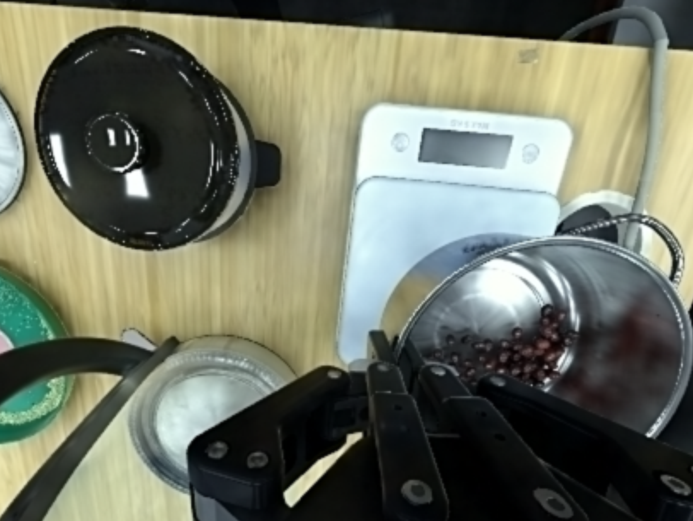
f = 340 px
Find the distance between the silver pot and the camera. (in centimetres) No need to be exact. 15 cm
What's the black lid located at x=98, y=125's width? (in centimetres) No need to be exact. 12 cm
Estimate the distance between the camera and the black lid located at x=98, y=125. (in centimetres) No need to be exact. 18 cm
